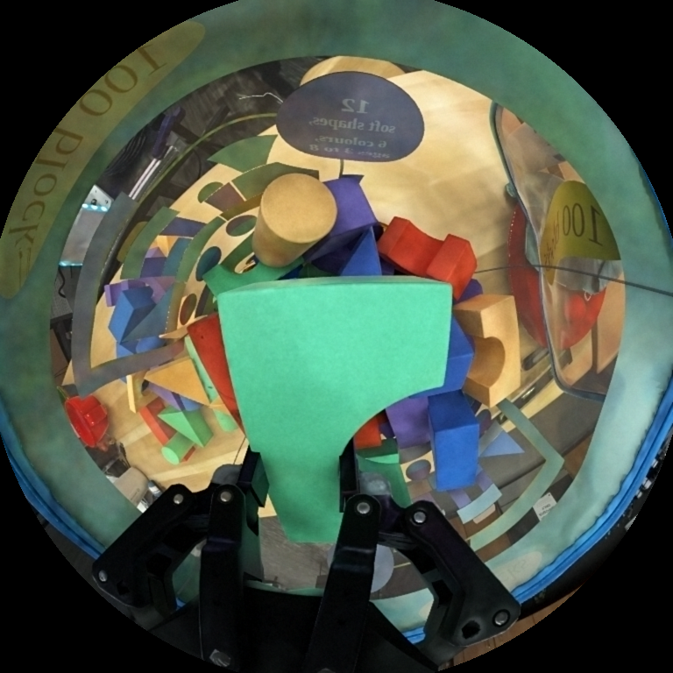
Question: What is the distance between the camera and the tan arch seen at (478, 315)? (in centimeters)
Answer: It's about 13.6 cm away.

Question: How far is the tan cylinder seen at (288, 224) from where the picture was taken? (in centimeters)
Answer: Maybe 10.2 cm.

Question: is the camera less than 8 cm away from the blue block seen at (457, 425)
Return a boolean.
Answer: False

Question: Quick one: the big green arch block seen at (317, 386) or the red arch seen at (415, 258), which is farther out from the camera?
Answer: I think the red arch.

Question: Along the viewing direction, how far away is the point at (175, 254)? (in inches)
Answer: 4.8 in or so.

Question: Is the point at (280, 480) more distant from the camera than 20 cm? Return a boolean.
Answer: False

